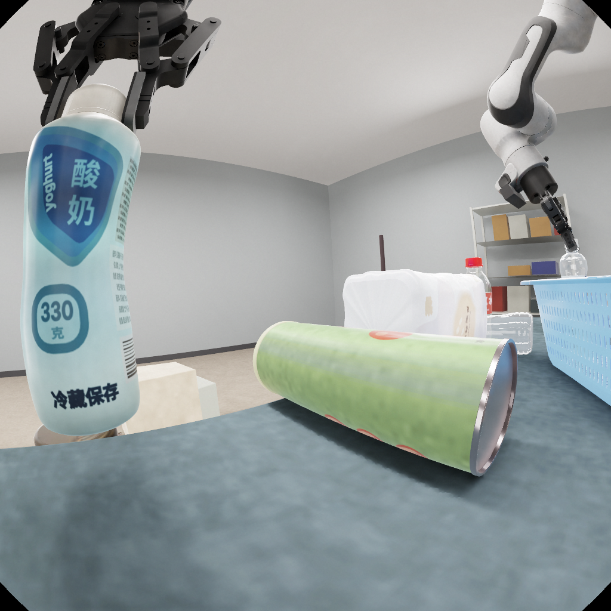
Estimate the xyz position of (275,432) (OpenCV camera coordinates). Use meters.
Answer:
(-0.021, 0.089, 0.185)

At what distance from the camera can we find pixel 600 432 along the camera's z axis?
98 millimetres

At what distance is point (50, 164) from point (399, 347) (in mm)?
188

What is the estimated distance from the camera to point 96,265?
0.10 meters

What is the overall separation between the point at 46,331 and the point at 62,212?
0.157ft

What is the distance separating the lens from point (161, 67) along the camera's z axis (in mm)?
110

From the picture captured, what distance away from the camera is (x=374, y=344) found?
6.17 inches

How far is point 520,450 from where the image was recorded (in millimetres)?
118

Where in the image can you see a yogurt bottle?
(74, 245)

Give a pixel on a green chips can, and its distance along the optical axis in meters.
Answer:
(437, 410), 0.108 meters

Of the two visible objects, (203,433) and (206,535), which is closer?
(206,535)

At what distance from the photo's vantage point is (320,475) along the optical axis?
13.2cm

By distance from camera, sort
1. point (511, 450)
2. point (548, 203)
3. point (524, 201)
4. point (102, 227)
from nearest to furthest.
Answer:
point (102, 227) < point (511, 450) < point (548, 203) < point (524, 201)

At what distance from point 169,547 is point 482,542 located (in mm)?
121

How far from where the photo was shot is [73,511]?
3.01 inches

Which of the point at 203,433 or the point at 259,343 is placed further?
the point at 259,343

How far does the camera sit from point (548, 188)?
1.201 ft

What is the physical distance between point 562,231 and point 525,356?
0.27m

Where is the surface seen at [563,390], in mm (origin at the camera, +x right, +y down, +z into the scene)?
(235, 77, 175)
